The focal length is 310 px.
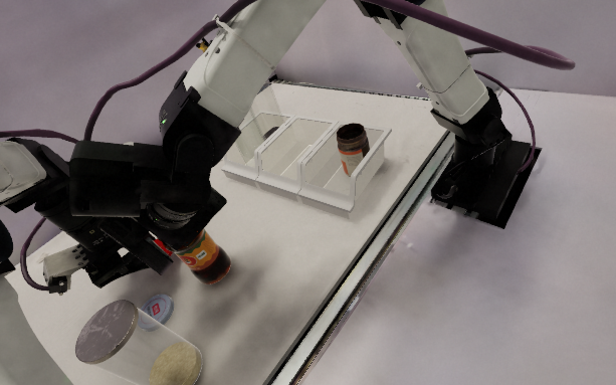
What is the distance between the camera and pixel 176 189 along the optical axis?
32.2 cm

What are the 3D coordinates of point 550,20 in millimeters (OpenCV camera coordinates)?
(466, -330, 586)

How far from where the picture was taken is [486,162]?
508mm

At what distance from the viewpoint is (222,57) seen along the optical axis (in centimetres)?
27.0

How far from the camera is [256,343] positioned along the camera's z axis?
451mm

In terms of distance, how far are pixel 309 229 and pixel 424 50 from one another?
351mm

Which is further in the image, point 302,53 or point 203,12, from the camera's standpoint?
point 302,53

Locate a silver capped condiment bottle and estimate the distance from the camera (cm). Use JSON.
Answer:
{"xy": [146, 349], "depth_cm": 35.8}

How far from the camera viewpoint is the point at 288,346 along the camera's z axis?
435mm

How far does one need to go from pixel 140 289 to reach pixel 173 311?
0.347 feet

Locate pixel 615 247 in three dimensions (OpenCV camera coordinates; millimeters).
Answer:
(408, 74, 402)

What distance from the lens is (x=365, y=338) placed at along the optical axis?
409mm

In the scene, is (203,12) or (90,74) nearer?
(90,74)

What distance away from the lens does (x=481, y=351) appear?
36.2 cm

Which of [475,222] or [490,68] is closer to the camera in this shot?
[475,222]

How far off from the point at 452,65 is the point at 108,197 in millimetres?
406

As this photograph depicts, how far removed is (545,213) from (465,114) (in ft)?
0.676

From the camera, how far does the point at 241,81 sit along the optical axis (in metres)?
0.285
